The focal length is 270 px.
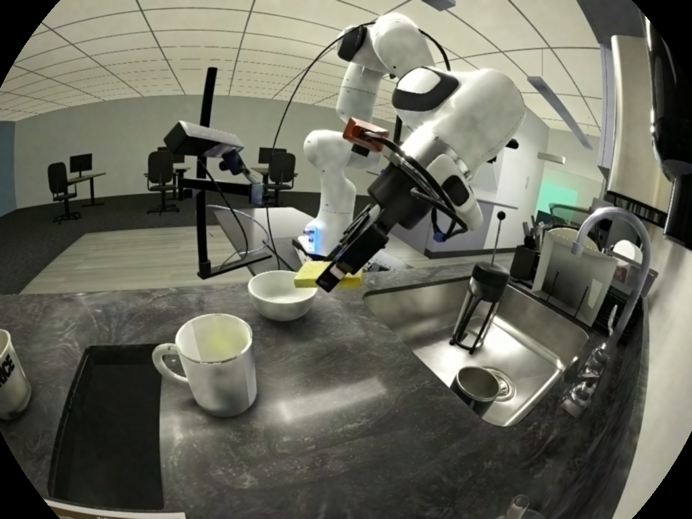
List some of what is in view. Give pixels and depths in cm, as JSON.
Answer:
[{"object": "white mug", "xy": [213, 367], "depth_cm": 20.2}, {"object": "white bowl", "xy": [290, 305], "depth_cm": 38.6}, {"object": "black french press", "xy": [470, 324], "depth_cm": 60.7}, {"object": "yellow kitchen sponge", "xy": [313, 273], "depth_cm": 33.7}]

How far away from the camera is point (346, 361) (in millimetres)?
357

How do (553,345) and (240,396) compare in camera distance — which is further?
(553,345)

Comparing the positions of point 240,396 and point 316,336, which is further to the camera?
point 316,336

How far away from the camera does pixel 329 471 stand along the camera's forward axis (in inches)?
7.80

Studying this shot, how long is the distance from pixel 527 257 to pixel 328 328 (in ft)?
2.190

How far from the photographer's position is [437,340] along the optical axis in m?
0.661

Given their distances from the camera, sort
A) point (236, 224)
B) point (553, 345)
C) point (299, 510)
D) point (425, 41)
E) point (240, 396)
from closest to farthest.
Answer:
point (299, 510) < point (240, 396) < point (425, 41) < point (553, 345) < point (236, 224)

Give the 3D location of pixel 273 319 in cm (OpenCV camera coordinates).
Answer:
(-12.1, 10.1, 42.5)

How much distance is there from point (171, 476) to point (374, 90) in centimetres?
87.2

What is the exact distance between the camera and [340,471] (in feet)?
0.654

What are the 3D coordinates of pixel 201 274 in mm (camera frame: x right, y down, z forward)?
(-423, 42, 698)

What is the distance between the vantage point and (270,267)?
2.736 feet

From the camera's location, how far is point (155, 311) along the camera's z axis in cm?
37.5

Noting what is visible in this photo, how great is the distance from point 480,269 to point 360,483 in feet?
1.713

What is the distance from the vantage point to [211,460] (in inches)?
7.14

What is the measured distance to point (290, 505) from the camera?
15.8 centimetres

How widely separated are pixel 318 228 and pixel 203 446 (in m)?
0.693
